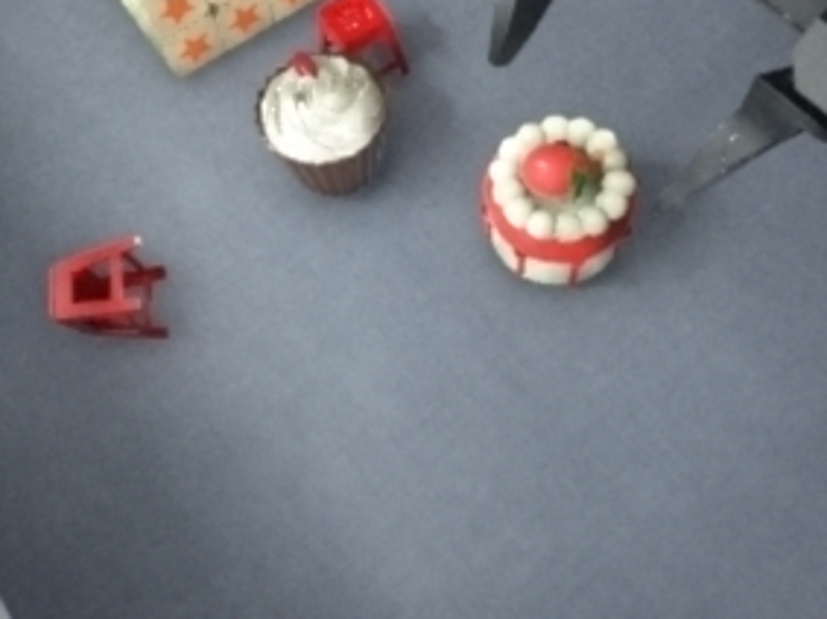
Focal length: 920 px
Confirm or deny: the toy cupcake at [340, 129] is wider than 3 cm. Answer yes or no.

yes

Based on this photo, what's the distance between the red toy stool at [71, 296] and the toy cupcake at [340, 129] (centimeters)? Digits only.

13.3

